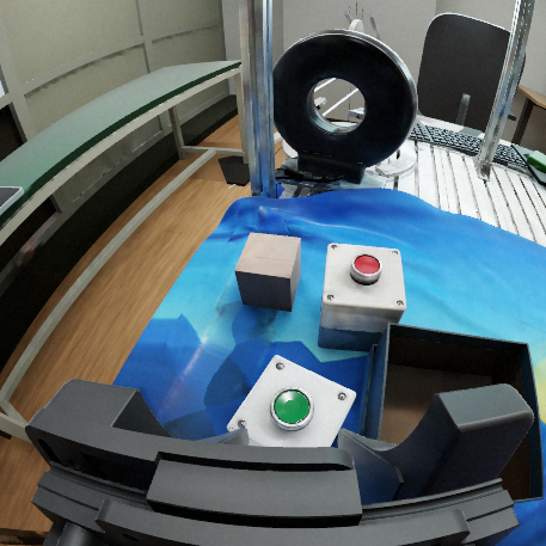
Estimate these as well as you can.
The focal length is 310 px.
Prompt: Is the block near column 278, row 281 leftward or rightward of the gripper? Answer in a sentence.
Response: To reach the block near column 278, row 281, the hand has to go left.

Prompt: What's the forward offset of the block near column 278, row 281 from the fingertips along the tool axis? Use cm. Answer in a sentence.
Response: Along the tool axis, the block near column 278, row 281 sits beyond the tool tip by 17.3cm.

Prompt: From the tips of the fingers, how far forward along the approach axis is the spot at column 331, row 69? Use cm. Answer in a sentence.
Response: The fingertips would draw even with the spot at column 331, row 69 after a forward move of 34.9cm.

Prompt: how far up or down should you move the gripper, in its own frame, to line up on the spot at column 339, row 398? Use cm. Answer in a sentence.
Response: The TCP, moving up or down in the gripper's own frame to center on the spot at column 339, row 398, needs to go 2.4cm down.

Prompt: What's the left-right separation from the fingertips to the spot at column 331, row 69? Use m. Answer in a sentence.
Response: Taken left-right from the claw, the spot at column 331, row 69 is located 0.050m right.

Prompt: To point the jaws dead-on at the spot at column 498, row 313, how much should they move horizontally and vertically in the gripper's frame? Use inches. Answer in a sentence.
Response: To center the spot at column 498, row 313 on the tool axis, the gripper moves 10.3in right and 1.3in down.

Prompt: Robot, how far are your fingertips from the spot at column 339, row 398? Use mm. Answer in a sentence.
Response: The spot at column 339, row 398 lies roughly 67mm from the fingertips.

